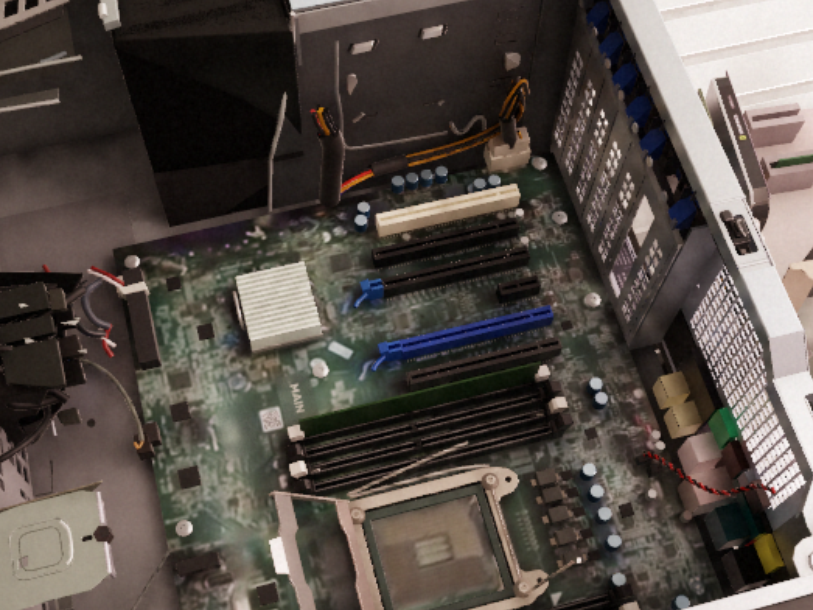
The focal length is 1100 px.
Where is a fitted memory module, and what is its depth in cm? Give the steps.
Location: (358, 419)
Edge pixels: (300, 429), (537, 371)
Apparent size = √((537 − 300)² + (429 − 371)²) = 244 px
Physical size ≈ 13.2 cm
Depth = focal length × physical size / apparent size = 1100 × 13.2 / 244 = 59.5 cm
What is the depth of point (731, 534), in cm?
56.7
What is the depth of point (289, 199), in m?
0.67
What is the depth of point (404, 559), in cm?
57.7
